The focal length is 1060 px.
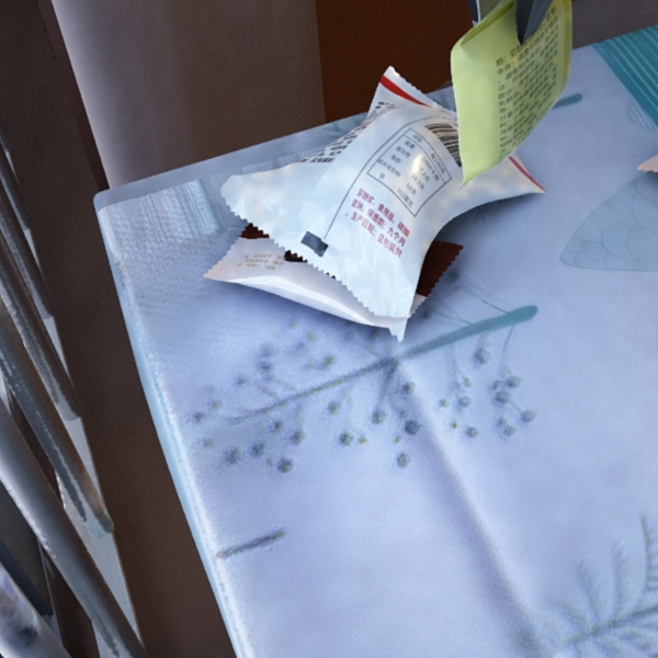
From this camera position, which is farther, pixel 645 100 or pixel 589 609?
pixel 645 100

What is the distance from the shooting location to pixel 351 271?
0.39 m

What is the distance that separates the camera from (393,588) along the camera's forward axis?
33.2cm

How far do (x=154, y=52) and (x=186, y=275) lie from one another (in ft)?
0.97

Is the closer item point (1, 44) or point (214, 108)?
point (214, 108)

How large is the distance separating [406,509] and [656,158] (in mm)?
182

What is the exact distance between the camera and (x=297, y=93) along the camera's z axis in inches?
31.63

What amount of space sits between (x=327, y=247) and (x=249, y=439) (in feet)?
0.25

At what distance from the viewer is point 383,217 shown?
1.257 ft

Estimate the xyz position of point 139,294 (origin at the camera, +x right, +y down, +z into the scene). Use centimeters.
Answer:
(-7.3, -1.3, 41.0)

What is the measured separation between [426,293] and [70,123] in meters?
0.92

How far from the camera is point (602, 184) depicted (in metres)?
0.43

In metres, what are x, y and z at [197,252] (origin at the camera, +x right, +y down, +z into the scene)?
(-0.052, -0.030, 0.421)

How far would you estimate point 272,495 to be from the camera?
354 millimetres

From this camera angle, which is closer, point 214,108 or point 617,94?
point 617,94

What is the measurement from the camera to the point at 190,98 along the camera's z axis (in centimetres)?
71.0

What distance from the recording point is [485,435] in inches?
14.29
